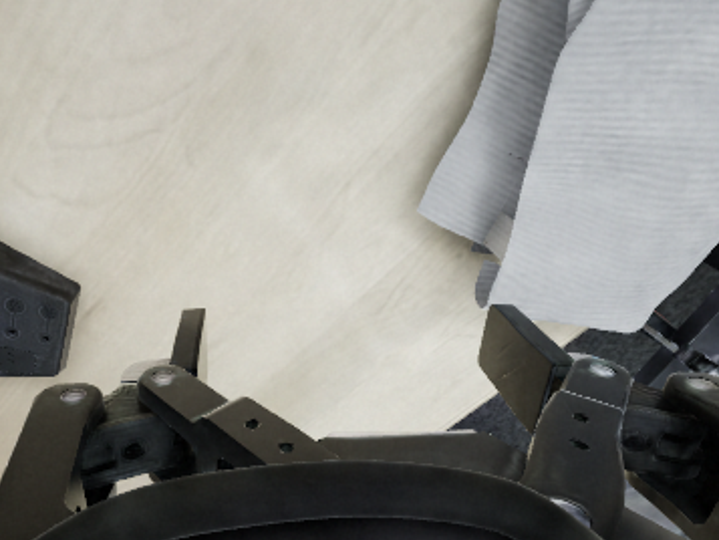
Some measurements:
| true distance the grey folded cloth located at 667,11 to the point at 695,15 (cm) | 1.1 |
| range delta the point at 395,345 minus the point at 587,516 (cm) | 22.2 |
| line length the point at 587,516 to the point at 685,327 (cm) | 48.1 |
| the point at 713,470 distance from lens (cm) | 12.6 |
